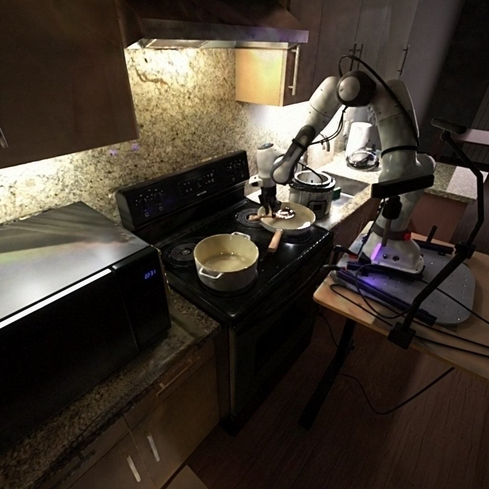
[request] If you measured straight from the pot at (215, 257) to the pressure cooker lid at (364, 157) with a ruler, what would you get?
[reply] Somewhere around 180 cm.
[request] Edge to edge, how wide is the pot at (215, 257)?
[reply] 24 cm wide.
